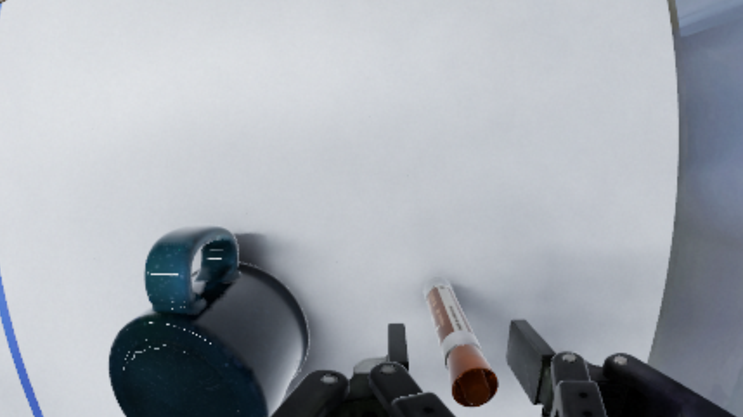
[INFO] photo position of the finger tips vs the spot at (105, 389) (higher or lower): higher
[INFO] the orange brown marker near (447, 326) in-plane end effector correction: left 0.3 cm / up 0.3 cm
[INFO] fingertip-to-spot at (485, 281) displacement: right 3.5 cm / up 0.2 cm / forward 8.1 cm
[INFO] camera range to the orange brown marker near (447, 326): 17.3 cm
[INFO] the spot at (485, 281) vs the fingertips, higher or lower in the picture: higher
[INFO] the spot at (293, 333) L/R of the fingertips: left
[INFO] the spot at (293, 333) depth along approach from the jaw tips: 5.8 cm
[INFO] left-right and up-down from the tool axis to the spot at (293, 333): left 8.7 cm / down 2.5 cm
